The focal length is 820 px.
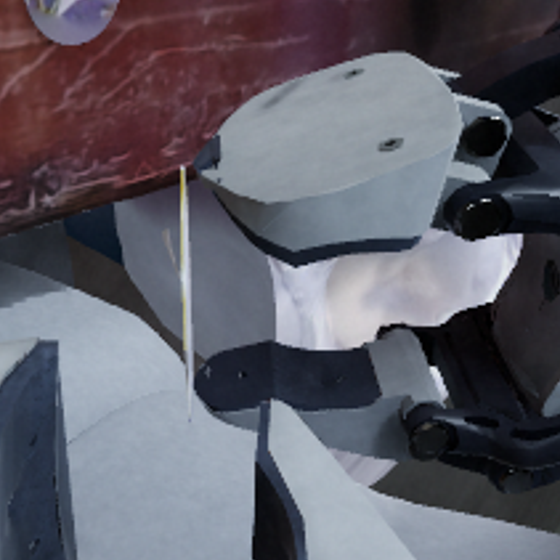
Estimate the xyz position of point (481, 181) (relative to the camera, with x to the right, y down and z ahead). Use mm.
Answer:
(33, -17, 140)

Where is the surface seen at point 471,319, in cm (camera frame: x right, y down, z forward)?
(4.5, 0.9, 19.9)

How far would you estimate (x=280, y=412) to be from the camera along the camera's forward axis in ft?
0.401

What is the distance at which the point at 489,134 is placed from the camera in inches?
5.67

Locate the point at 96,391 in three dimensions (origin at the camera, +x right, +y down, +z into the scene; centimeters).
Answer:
(-9.6, 5.8, 42.0)

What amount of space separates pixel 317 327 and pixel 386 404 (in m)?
0.660

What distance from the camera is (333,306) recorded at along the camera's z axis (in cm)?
92.2

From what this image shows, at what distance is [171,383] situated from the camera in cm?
46.1

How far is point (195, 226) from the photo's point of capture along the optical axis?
2.822 ft

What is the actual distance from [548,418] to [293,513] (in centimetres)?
8.2

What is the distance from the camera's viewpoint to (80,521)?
14.39 inches

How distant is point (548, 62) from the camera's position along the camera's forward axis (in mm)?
145

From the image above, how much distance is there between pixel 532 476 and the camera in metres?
0.189

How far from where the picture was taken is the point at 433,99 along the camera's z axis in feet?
0.474
